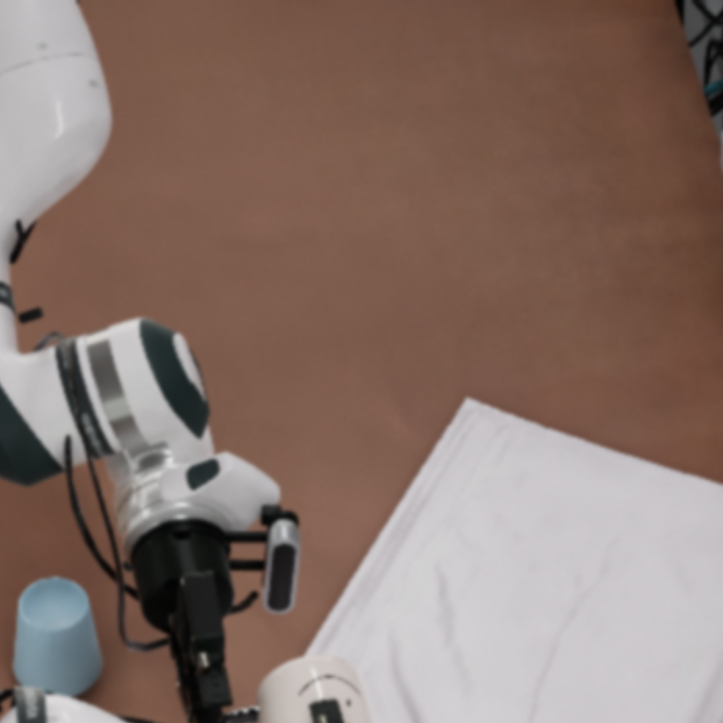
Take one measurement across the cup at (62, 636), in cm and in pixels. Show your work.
Actual span ≈ 6.8 cm
Opposite edges: (16, 632), (96, 639)
Span in the image = sqrt((96 - 16)^2 + (639 - 632)^2) = 80 px
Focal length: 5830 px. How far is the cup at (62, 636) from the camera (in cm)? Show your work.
Depth = focal length * actual span / span in the image = 5830 * 6.8 / 80 = 495.6 cm
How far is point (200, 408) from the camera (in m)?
4.60
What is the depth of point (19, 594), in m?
4.96
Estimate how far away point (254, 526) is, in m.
4.99
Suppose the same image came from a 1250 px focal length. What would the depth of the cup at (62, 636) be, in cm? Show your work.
Depth = focal length * actual span / span in the image = 1250 * 6.8 / 80 = 106.2 cm
